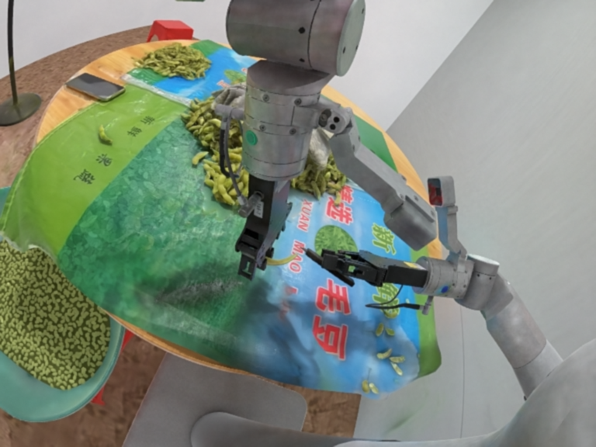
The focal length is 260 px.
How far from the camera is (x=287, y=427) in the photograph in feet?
2.098

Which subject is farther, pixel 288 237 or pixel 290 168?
pixel 288 237

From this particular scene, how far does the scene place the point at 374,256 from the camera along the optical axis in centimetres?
36.2

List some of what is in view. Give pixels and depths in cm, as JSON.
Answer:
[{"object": "black smartphone", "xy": [86, 88], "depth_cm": 40.6}, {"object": "teal plastic basin", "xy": [84, 392], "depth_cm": 28.6}]

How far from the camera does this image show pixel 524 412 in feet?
0.134

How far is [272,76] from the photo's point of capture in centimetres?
15.8

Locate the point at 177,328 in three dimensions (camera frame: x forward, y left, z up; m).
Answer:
(0.282, 0.147, -0.128)

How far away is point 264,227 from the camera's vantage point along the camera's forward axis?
25.5cm

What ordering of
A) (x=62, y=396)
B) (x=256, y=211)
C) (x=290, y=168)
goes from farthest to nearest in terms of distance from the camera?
1. (x=62, y=396)
2. (x=256, y=211)
3. (x=290, y=168)

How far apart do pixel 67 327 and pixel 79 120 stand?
1.354 feet

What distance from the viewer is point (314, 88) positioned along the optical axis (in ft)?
0.529

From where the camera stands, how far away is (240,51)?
0.155 metres

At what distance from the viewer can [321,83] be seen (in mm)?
159

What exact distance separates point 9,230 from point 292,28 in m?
0.501

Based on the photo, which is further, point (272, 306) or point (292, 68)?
point (272, 306)

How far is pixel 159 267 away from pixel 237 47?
0.283m

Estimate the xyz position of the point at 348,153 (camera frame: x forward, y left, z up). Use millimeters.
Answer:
(179, -36, 49)

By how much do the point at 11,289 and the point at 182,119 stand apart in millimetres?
551
